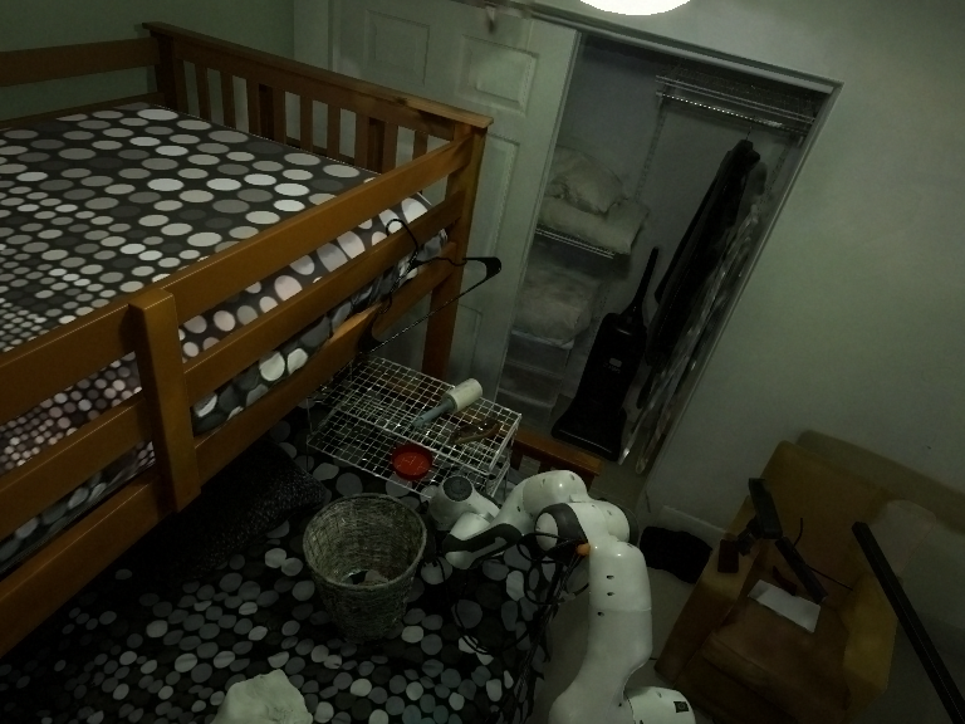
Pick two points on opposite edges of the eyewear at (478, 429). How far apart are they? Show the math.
Physical size ≈ 14.0 cm
Edge pixels: (448, 440), (498, 423)
Size in the image = √((498 - 448)² + (440 - 423)²) = 53 px
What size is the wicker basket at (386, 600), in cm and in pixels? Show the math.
Physical size ≈ 32.6 cm
Edge pixels: (337, 628), (378, 494)
Size in the image = √((378 - 337)² + (628 - 494)²) = 140 px
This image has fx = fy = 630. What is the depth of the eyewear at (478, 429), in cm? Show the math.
Depth = focal length · physical size / size in the image = 630 · 14.0 / 53 = 166.4 cm
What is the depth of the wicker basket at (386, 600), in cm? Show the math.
Depth = focal length · physical size / size in the image = 630 · 32.6 / 140 = 146.7 cm
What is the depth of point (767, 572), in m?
2.342
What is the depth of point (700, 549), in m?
2.862
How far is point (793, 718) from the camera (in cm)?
205.8
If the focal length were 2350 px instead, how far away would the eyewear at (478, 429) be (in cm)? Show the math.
Depth = focal length · physical size / size in the image = 2350 · 14.0 / 53 = 620.8 cm
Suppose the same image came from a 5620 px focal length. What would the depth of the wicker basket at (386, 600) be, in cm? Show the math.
Depth = focal length · physical size / size in the image = 5620 · 32.6 / 140 = 1308.7 cm
